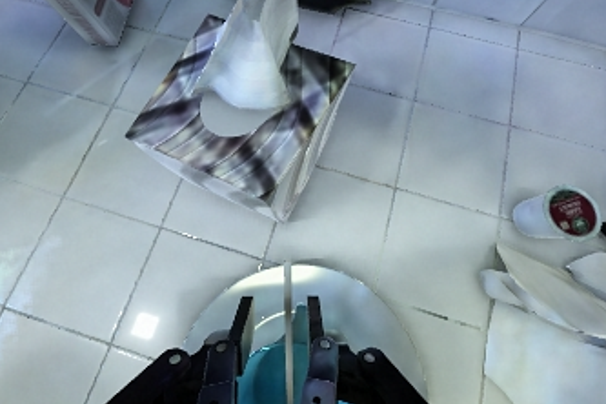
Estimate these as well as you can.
The separation between the fingertips and the striped tissue box at x=232, y=155 measures 10.0cm.
Horizontally, the white cloth at x=572, y=366 is offset from the gripper to the right.
Centering the tool tip on the small white container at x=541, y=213 calls for a sideways translation of 22.9cm to the right.
The white cloth at x=572, y=366 sits 23.6cm from the camera.
